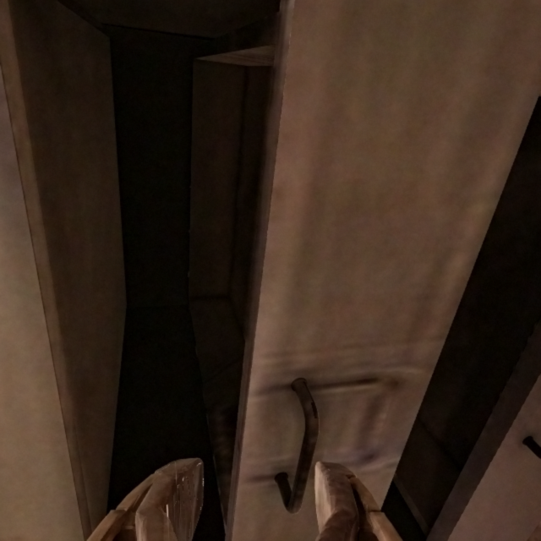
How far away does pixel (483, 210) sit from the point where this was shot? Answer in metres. approximately 0.216 m
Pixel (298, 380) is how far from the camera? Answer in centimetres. approximately 23.6 cm
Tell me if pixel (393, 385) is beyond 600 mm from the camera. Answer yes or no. no
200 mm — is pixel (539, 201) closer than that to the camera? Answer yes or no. no
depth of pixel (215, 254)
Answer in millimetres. approximately 853 mm
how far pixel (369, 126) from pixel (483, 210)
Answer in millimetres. approximately 91 mm
